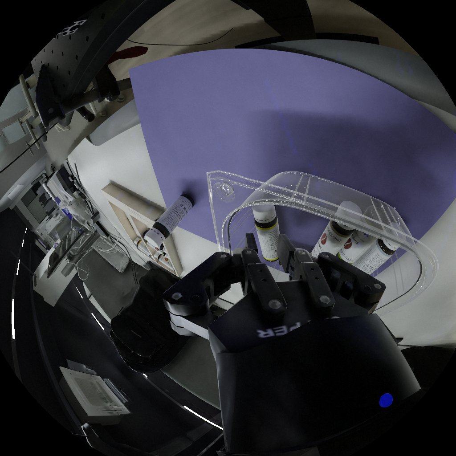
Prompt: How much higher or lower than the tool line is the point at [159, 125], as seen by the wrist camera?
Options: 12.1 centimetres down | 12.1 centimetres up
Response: 12.1 centimetres up

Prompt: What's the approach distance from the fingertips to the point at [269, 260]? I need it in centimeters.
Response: 2.2 centimetres.

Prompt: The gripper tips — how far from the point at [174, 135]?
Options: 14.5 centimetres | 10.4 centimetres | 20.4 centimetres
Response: 14.5 centimetres

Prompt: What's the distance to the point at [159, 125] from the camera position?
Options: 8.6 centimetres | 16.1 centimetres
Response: 16.1 centimetres

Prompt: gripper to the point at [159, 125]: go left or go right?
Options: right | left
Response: left

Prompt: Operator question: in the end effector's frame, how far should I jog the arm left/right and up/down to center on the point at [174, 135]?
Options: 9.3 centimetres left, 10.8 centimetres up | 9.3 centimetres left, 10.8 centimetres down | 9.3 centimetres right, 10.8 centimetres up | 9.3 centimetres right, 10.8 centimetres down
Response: 9.3 centimetres left, 10.8 centimetres up

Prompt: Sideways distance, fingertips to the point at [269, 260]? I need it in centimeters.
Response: 1.1 centimetres right.

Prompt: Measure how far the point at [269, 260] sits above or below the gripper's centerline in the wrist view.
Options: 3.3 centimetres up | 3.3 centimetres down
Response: 3.3 centimetres down

